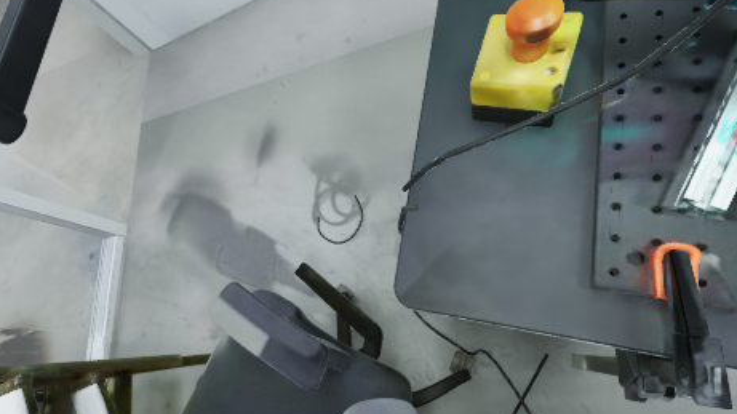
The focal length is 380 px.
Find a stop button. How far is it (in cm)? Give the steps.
Location: (510, 77)
Opposite edges: (481, 47), (567, 72)
Size in pixels = √((567 - 481)² + (72 - 47)²) = 90 px
Physical size ≈ 7.2 cm
Depth = focal length · physical size / size in pixels = 380 · 7.2 / 90 = 30.4 cm
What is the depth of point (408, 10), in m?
1.46
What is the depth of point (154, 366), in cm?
105.5
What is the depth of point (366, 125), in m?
1.36
